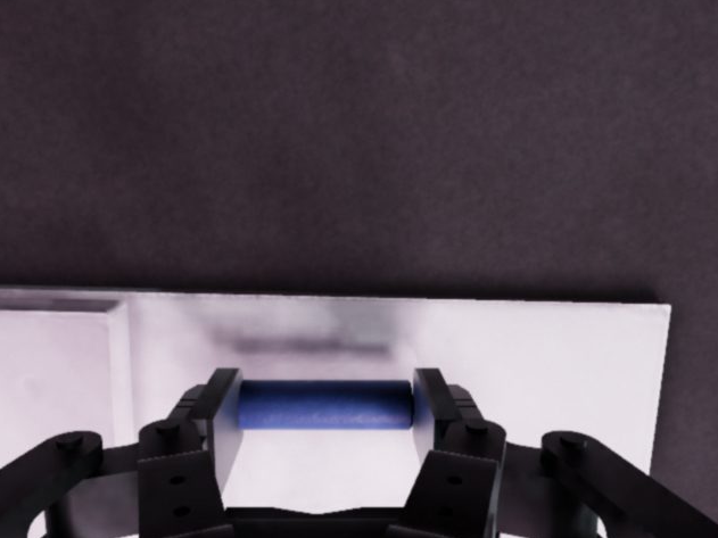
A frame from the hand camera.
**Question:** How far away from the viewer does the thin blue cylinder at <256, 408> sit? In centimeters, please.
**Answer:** The camera is 15.8 cm from the thin blue cylinder at <256, 408>.

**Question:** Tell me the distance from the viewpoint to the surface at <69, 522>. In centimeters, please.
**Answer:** The surface at <69, 522> sits about 11.1 cm away.

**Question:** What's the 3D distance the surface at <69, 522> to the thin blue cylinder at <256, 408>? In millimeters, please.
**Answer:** About 56 mm.

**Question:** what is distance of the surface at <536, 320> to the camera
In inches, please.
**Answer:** Approximately 7.1 in.

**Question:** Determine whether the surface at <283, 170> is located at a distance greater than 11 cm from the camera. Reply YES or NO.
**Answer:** YES

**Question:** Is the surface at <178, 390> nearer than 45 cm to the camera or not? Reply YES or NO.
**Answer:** YES

